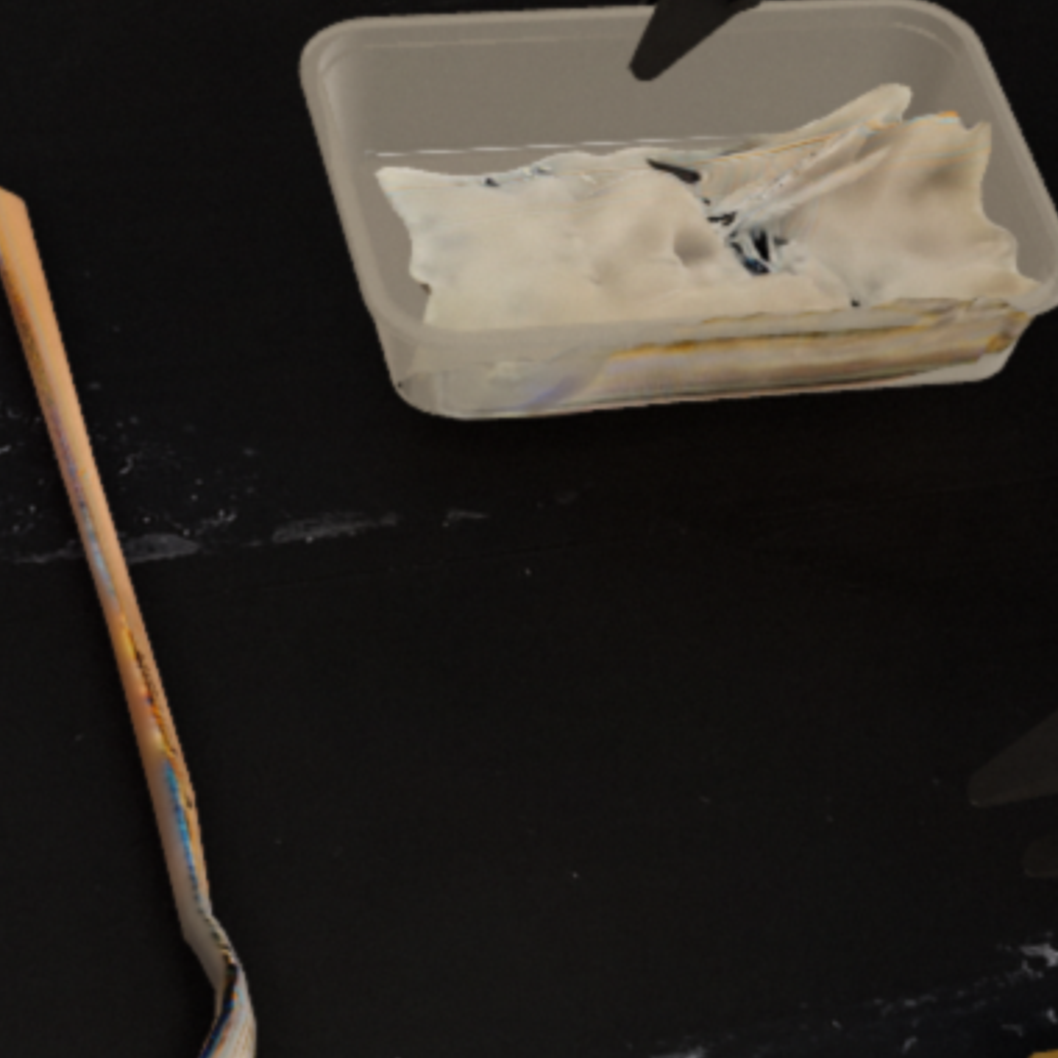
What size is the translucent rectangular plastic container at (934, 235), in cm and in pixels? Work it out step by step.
Real size ≈ 17.5 cm
Edges: (342, 223), (1043, 186)
Size in the image = √((1043 − 342)² + (223 − 186)²) = 702 px
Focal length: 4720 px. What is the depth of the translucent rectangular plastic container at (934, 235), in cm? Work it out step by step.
Distance = focal length × real size / size in the image = 4720 × 17.5 / 702 = 117.7 cm
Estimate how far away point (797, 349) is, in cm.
111.7
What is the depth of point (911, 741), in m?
1.074
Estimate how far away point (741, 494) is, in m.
1.125
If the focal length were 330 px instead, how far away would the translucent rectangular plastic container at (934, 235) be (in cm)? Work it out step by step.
Distance = focal length × real size / size in the image = 330 × 17.5 / 702 = 8.2 cm
